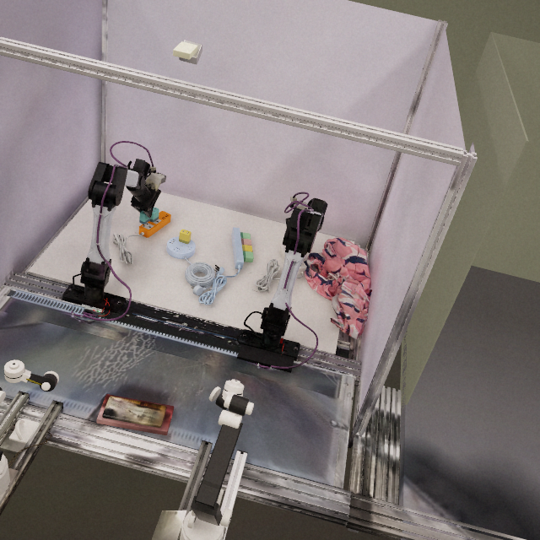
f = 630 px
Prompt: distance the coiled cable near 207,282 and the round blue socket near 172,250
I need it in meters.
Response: 0.22 m.

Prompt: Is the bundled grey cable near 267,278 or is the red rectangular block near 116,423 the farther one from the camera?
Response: The bundled grey cable.

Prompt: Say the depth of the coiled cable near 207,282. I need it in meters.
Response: 2.26 m.

